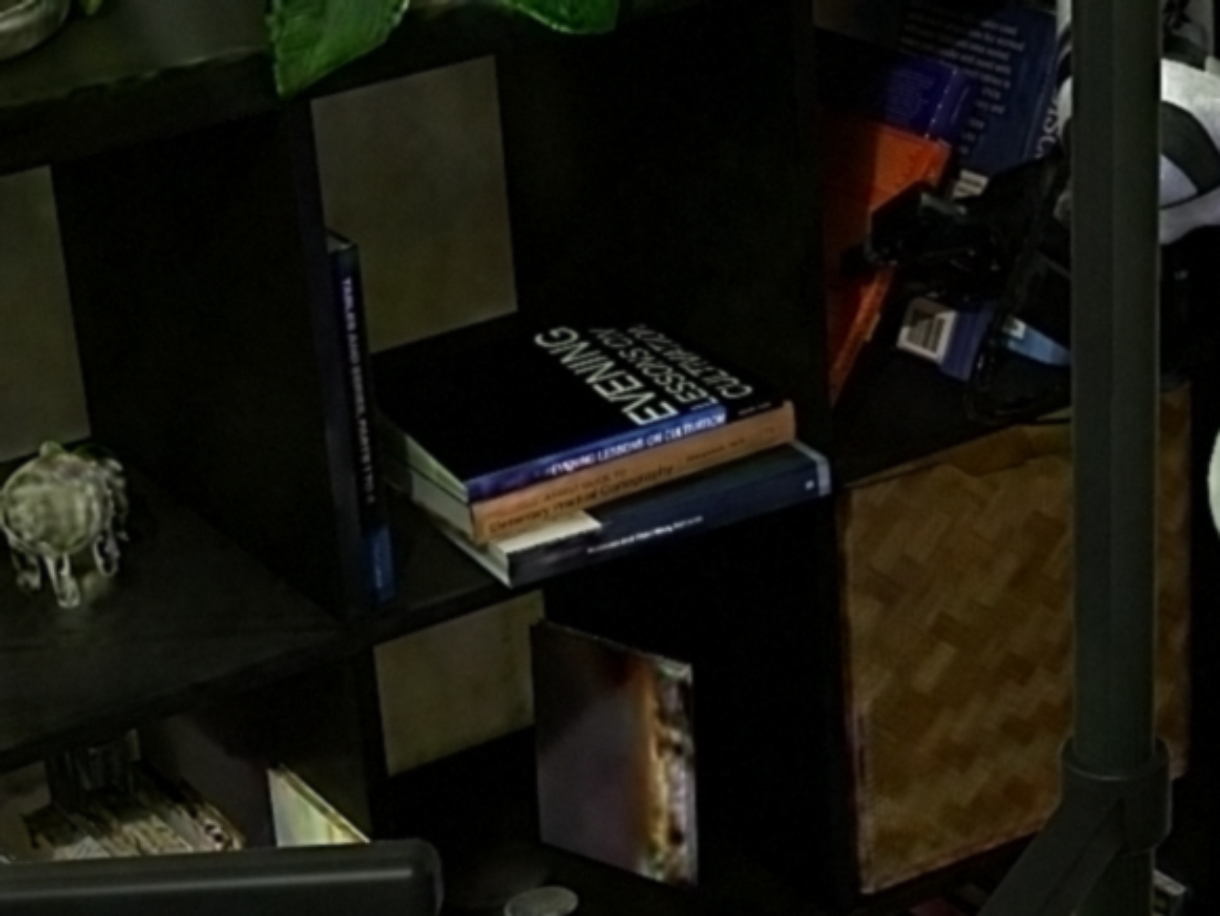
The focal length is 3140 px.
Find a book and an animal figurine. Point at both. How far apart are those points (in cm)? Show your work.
Book: at (477, 396), depth ≈ 204.1 cm
Animal figurine: at (59, 515), depth ≈ 194.7 cm
Difference in the image plane ≈ 26.4 cm
Depth difference = 204.1 - 194.7 = 9.4 cm
Total distance = √(difference in the image plane² + depth difference²) = √(26.4² + 9.4²) = 28.0 cm
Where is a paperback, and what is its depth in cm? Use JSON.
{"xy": [645, 816], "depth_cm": 228.1}
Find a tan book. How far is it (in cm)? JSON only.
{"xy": [551, 494], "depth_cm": 197.6}
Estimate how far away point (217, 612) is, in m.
1.953
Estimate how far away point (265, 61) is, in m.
1.759
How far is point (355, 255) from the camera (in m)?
1.860
